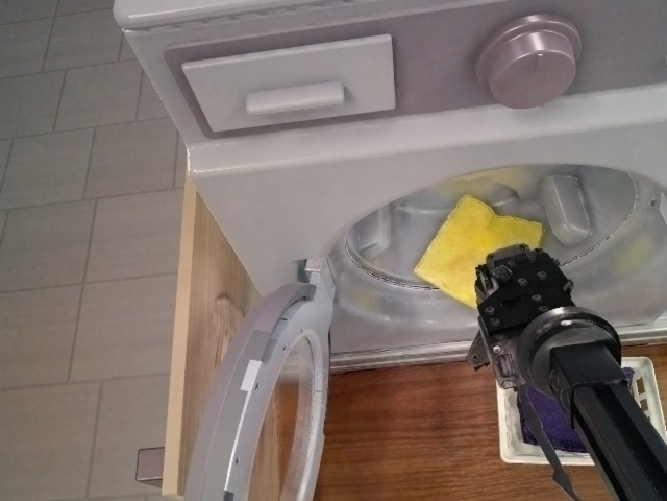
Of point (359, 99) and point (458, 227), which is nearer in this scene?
point (359, 99)

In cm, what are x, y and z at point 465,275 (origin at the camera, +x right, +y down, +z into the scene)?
(12.7, 2.4, 57.2)

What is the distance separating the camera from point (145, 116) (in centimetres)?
207.2

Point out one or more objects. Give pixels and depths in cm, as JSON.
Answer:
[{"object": "washing machine soap drawer", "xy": [251, 99], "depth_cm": 29.6}, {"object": "white basket", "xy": [514, 419], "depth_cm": 61.6}, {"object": "washing machine dial", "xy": [511, 66], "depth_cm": 27.2}, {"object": "washing machine door", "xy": [278, 334], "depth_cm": 36.6}]

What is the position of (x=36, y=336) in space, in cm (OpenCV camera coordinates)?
(-86.3, 25.0, 172.6)

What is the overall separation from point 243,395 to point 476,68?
20.8 centimetres

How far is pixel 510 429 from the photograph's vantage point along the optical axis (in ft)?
2.02

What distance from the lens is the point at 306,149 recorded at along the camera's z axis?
0.34m

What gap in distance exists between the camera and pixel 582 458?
54.3 cm

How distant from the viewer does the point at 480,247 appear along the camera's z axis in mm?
590

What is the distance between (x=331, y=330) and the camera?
0.57 m

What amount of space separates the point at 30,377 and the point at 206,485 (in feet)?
5.22

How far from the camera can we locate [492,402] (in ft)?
2.06

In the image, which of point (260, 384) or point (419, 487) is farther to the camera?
point (419, 487)

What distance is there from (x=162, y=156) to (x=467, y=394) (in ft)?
5.22

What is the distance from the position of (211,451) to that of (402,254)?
32.0 centimetres

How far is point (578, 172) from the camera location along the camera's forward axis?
21.45 inches

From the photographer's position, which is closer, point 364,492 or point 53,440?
point 364,492
